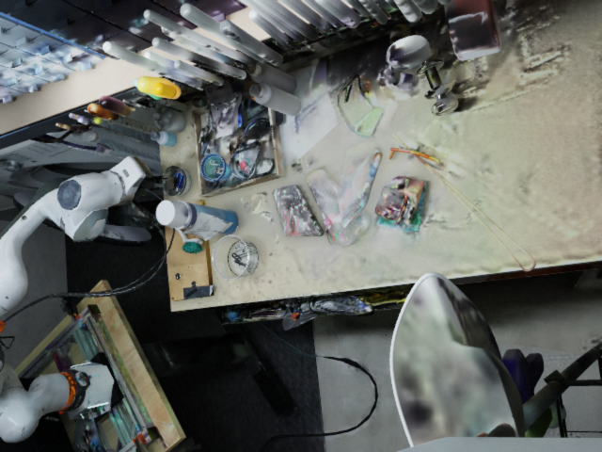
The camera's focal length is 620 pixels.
The z-distance from the camera to the flat rectangular package at (294, 220) is 1.5 m.
Between the point at (436, 126) and the point at (12, 413), the more distant from the lens is the point at (12, 413).
Of the point at (260, 393) and the clear plastic tub at (229, 273), the more remote from the camera is the point at (260, 393).
The segment joining the flat rectangular package at (294, 220) and the point at (378, 85) has a length of 0.4 m.
